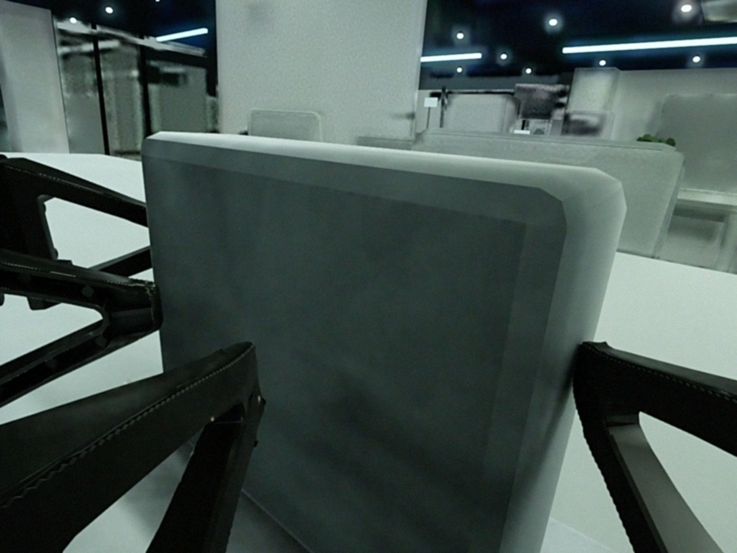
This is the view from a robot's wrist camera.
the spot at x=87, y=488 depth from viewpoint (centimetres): 4
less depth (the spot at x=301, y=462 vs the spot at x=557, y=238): spot at x=557, y=238
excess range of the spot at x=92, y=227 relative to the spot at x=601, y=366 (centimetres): 47
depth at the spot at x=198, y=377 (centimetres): 6
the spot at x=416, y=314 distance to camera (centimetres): 9
